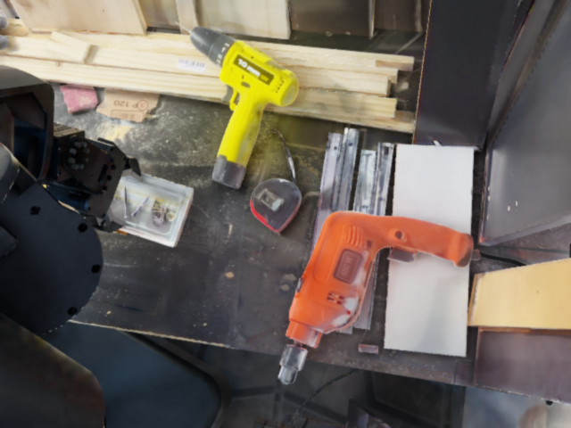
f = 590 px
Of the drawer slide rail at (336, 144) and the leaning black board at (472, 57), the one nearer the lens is the leaning black board.
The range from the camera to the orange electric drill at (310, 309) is 71.7 centimeters.
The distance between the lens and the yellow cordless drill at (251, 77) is 79.3 centimeters.
